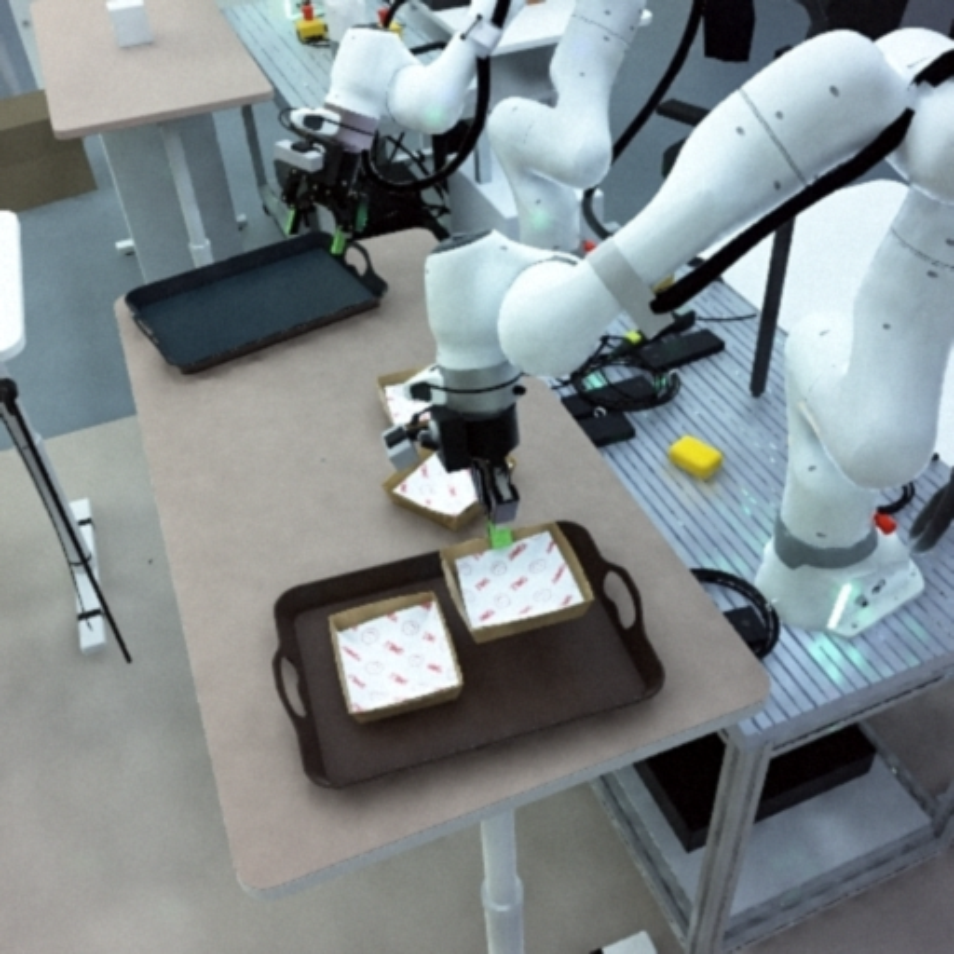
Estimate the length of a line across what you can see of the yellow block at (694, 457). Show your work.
Real size: about 7.6 cm
Opposite edges: (673, 445), (716, 469)
Apparent size = sqrt((716 - 673)^2 + (469 - 445)^2) = 49 px
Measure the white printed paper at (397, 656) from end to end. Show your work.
Real size: about 11.9 cm
Opposite edges: (344, 672), (447, 642)
Apparent size = sqrt((447 - 344)^2 + (672 - 642)^2) = 107 px
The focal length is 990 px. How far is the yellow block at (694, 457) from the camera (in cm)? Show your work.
Depth = focal length * real size / apparent size = 990 * 7.6 / 49 = 153.6 cm
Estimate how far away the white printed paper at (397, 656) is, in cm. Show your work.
Depth = focal length * real size / apparent size = 990 * 11.9 / 107 = 110.1 cm
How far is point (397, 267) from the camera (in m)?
1.829
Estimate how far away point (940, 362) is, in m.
1.029
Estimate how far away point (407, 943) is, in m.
1.801
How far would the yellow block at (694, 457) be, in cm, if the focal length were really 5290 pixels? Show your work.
Depth = focal length * real size / apparent size = 5290 * 7.6 / 49 = 820.5 cm
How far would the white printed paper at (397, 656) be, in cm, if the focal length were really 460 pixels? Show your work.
Depth = focal length * real size / apparent size = 460 * 11.9 / 107 = 51.2 cm
